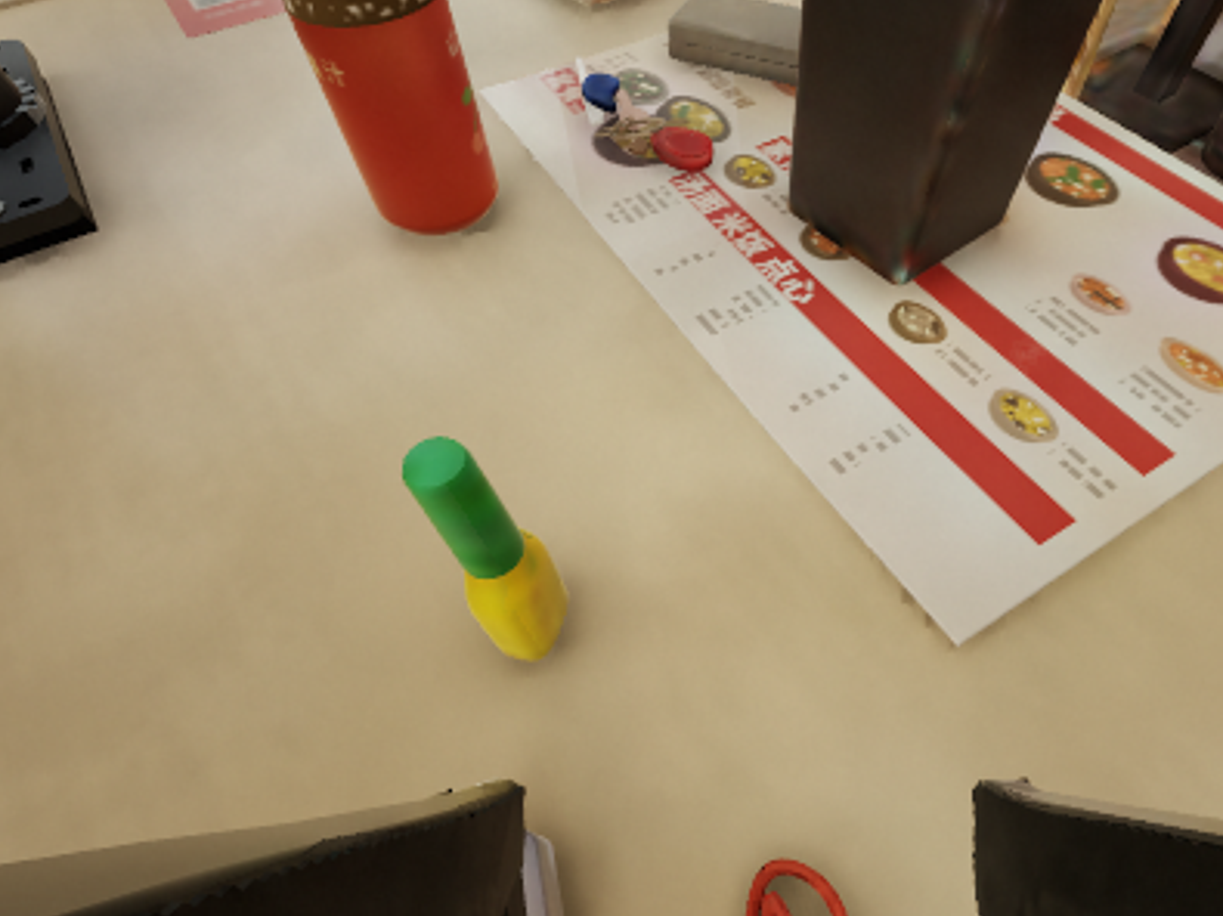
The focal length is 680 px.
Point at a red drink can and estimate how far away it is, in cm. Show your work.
Location: (431, 181)
Edges: (328, 103), (461, 44)
Span in the image = sqrt((461 - 328)**2 + (103 - 44)**2) = 145 px
Real span ~ 6.3 cm
Distance = focal length * real span / span in the image = 680 * 6.3 / 145 = 29.5 cm
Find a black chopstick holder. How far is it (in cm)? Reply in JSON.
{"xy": [905, 54], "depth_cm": 25.1}
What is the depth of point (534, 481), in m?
0.270
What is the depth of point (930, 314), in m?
0.317
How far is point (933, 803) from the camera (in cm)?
20.8
